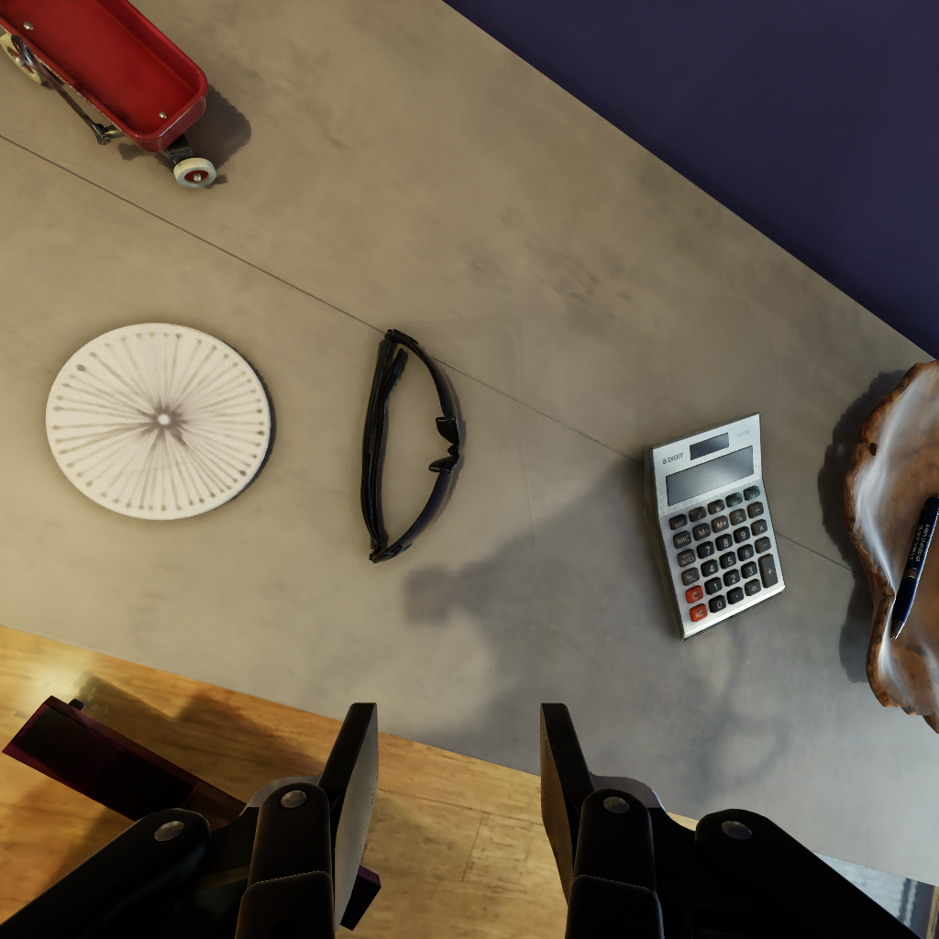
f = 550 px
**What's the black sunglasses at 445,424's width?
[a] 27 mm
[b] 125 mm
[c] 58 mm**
[c]

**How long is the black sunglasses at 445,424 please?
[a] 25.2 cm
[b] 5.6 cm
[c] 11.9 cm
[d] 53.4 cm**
[c]

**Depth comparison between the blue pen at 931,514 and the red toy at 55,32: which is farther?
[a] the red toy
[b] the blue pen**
[b]

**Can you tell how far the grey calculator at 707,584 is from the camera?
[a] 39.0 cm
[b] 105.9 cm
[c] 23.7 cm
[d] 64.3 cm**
[a]

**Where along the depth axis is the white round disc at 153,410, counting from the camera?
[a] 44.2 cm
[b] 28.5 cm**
[b]

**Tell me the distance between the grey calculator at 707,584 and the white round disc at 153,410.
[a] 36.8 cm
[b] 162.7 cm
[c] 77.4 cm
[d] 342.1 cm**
[a]

